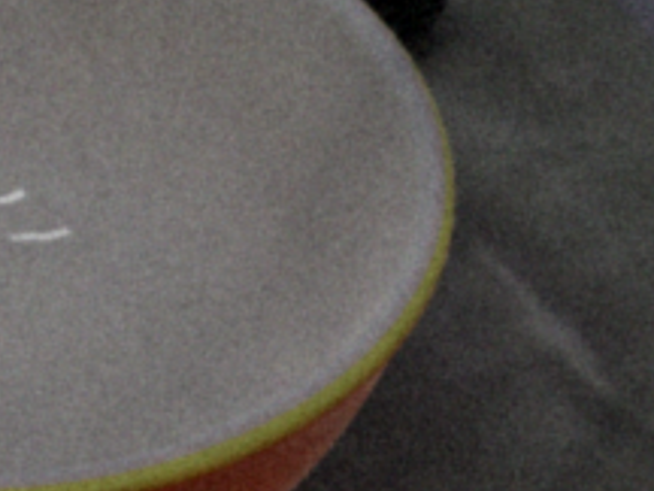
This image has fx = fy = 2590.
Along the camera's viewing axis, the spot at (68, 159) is 33.6 centimetres out.
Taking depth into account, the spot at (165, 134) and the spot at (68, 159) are 1.4 centimetres apart.
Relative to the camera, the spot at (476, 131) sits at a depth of 39.3 centimetres.
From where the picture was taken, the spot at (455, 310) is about 36.1 centimetres away.
